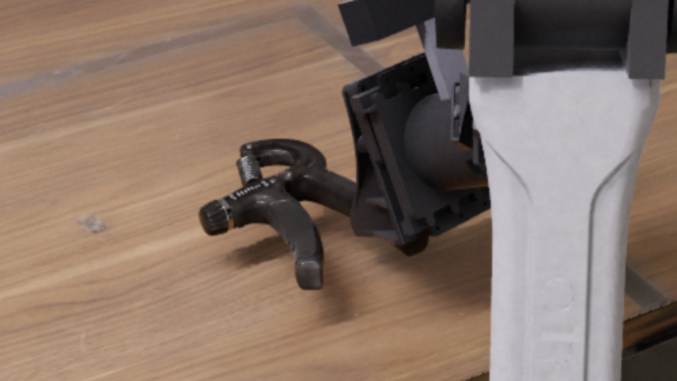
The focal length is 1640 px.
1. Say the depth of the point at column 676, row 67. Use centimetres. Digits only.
127.4
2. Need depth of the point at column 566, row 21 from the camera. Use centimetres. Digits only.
55.4
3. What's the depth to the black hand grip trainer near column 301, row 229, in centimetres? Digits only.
100.6
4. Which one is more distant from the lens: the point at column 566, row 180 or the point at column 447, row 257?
point at column 447, row 257
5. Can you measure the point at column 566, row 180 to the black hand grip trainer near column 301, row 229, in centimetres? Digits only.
45.2
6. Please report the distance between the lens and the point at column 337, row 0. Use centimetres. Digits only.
139.2
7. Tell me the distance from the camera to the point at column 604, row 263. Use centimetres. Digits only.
57.6
